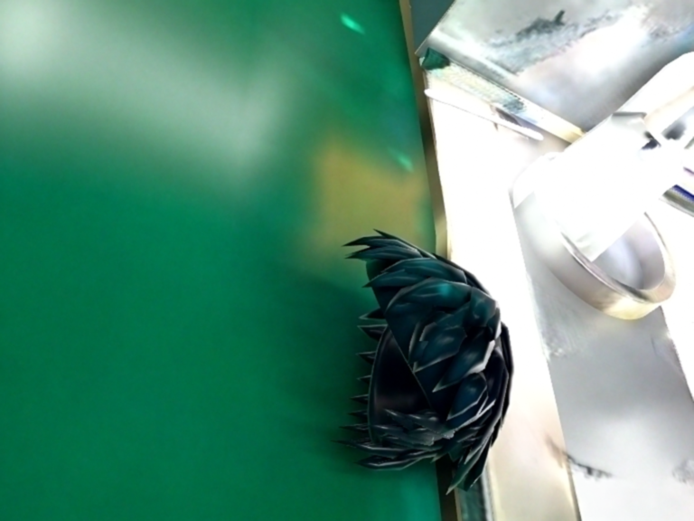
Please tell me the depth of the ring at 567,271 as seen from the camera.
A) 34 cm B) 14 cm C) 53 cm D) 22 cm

A

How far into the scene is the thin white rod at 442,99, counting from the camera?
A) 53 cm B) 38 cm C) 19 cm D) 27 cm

B

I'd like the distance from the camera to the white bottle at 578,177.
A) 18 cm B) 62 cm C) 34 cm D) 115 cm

C

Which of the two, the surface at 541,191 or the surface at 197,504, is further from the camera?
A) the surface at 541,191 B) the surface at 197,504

A

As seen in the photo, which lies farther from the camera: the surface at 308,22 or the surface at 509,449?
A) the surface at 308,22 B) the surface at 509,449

A

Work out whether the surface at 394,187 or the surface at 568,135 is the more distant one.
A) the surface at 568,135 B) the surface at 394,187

A

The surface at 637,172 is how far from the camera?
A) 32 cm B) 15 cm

A

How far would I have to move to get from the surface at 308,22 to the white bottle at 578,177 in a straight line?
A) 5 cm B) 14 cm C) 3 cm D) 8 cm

B

